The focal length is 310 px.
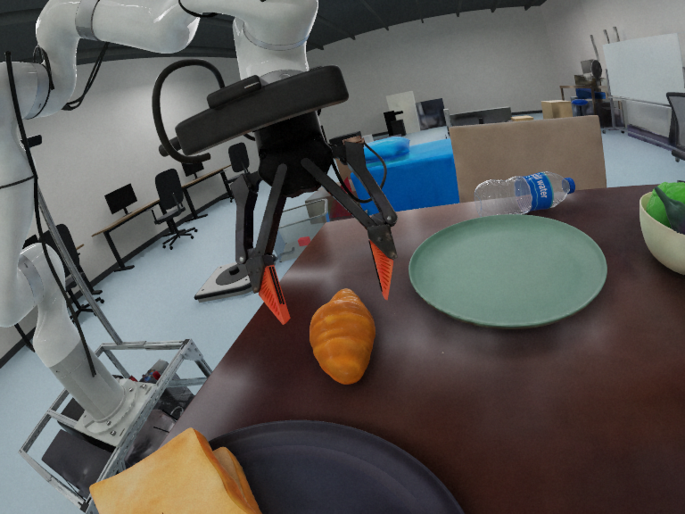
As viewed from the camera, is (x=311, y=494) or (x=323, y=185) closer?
(x=311, y=494)

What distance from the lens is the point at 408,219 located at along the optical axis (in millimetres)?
598

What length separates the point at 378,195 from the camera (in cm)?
30.4

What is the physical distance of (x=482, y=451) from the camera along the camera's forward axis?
0.585 feet

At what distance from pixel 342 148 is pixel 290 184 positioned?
6.7 cm

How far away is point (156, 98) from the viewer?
138 mm

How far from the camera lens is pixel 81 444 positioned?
19.35 inches

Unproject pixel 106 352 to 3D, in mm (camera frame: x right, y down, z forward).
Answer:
(-876, 356, 876)

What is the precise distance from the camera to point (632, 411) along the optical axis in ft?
0.467

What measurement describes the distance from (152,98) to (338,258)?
16.30 inches

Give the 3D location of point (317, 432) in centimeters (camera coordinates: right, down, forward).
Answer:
(-2.0, 14.0, 21.9)

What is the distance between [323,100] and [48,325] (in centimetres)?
69.3

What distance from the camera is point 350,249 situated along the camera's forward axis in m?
0.548

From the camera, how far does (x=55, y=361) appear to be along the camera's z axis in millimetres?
422

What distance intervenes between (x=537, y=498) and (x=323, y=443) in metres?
0.165

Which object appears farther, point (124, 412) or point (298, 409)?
point (124, 412)

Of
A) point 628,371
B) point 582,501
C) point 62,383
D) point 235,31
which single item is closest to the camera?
point 582,501
